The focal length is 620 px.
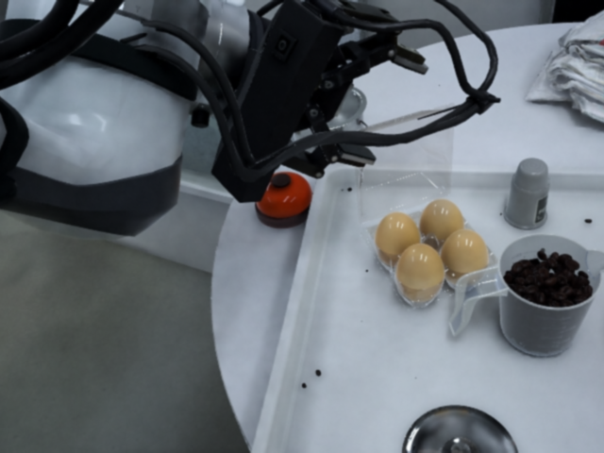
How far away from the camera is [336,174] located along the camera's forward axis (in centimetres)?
72.4

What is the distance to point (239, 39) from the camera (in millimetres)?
410

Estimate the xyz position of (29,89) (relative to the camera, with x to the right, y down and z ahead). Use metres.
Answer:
(-0.124, -0.063, 0.285)

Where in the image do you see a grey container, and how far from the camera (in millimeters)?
(527, 175), 611 millimeters

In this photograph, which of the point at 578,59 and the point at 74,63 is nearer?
the point at 74,63

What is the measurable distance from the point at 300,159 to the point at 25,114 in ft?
0.88

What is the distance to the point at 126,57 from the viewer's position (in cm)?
28.4

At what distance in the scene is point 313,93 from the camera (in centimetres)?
48.5

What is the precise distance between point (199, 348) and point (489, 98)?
4.071 ft

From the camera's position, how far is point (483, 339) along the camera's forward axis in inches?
22.11

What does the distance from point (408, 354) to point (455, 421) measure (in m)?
0.08

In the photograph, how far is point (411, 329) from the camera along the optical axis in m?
0.58

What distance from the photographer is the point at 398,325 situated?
58.6cm

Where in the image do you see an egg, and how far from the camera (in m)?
(403, 233), 0.586 m

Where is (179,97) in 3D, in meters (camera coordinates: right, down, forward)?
(-0.062, -0.066, 0.317)

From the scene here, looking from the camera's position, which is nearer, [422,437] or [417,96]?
[422,437]

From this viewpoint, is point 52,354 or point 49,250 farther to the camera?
point 49,250

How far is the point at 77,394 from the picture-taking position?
4.752ft

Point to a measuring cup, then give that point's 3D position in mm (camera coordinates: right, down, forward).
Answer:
(559,332), at (213, 88, 503)

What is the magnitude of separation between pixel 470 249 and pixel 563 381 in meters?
0.14
